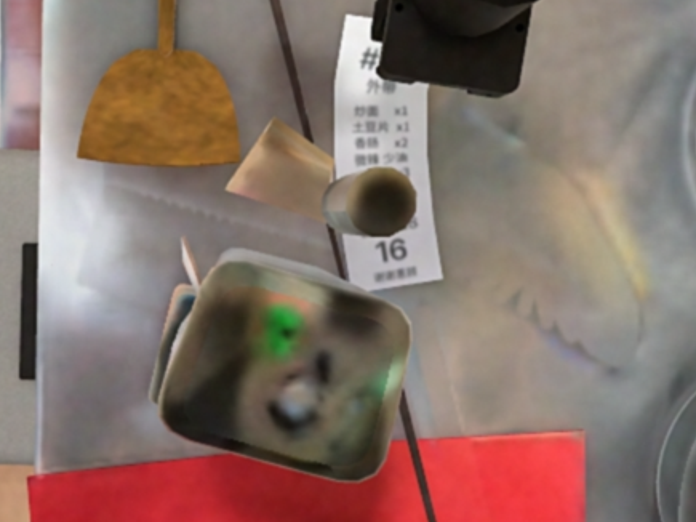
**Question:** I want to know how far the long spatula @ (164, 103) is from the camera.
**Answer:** around 0.395 m

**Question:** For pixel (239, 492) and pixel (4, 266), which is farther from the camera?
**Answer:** pixel (4, 266)

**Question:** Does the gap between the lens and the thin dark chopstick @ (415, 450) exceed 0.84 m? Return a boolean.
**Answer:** false

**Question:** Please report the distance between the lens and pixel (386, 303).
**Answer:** around 0.279 m

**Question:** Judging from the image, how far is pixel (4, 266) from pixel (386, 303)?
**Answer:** around 0.862 m

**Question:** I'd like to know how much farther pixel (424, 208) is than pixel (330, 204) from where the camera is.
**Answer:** around 0.158 m

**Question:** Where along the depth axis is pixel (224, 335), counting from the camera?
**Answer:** around 0.259 m

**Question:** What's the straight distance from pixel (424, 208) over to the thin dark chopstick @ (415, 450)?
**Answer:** around 0.147 m

